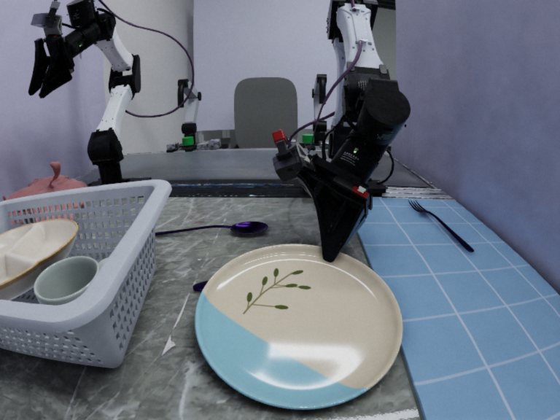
Of the purple spoon at pixel [243, 227] and the plastic basket at pixel [77, 315], the one in front from the camera's view is the plastic basket.
The camera sees the spot at [518, 168] at a depth of 39 centimetres.
From where the picture was taken, the purple utensil at pixel [462, 242] is about 41 centimetres away.
The depth of the spot at [288, 281] is 32 centimetres.
From where the picture was taken, the spot at [180, 315] is about 29 centimetres away.
The estimated depth of the spot at [421, 251] from the camera is 41 centimetres.
The distance between the camera and the spot at [337, 286] comes out to 31 centimetres.
